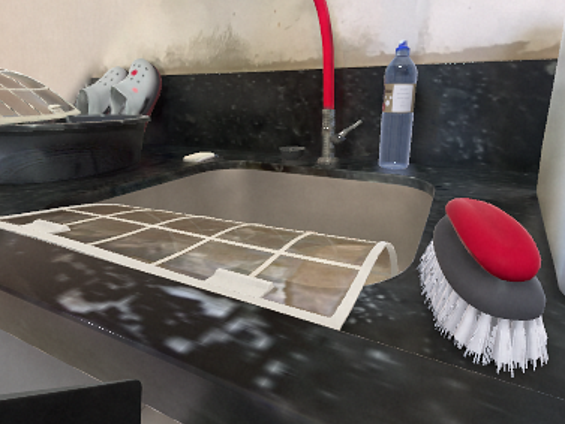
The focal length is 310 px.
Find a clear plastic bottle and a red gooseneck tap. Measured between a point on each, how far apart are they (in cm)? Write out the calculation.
Clear plastic bottle: pixel (391, 132), depth ≈ 57.6 cm
Red gooseneck tap: pixel (328, 129), depth ≈ 63.4 cm
Gap across the image ≈ 11.8 cm
Depth gap = 63.4 - 57.6 = 5.8 cm
Distance = sqrt(gap across the image^2 + depth gap^2) = sqrt(11.8^2 + 5.8^2) = 13.1 cm
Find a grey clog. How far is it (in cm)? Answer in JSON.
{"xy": [147, 81], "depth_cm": 81.9}
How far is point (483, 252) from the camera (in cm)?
16.3
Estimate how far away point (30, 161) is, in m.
0.484
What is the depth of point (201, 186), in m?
0.674
